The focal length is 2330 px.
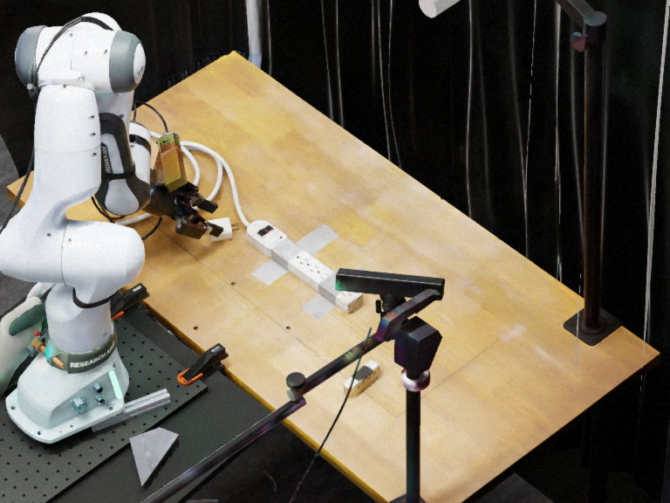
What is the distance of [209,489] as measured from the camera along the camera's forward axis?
16.528 ft

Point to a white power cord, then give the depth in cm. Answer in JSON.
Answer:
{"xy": [192, 146], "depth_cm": 466.7}

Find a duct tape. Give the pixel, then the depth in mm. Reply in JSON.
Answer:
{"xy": [270, 275], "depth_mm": 4438}

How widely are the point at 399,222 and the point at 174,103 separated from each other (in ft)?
1.913

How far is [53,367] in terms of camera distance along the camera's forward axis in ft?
13.380

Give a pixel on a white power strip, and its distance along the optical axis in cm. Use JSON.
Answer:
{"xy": [304, 265], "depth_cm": 441.6}

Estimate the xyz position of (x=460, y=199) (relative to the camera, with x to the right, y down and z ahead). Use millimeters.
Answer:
(245, -101, 4555)

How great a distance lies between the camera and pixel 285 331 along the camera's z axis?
170.65 inches

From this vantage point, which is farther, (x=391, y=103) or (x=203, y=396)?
(x=391, y=103)

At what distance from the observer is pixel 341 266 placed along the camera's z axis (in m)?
4.449

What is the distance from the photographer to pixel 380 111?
4.751m

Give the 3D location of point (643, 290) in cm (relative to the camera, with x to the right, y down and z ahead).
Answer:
(57.3, 7.2, 433.1)

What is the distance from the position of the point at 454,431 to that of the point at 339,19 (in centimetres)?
92.8

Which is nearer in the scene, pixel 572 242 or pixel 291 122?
pixel 572 242

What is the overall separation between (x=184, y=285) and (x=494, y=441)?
694 mm

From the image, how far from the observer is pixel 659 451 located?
4.544 m

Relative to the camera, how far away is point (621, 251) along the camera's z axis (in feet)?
14.000

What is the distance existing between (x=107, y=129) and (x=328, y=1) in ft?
2.393

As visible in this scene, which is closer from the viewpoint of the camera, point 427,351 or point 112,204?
point 427,351

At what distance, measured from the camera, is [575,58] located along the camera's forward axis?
4.011 meters
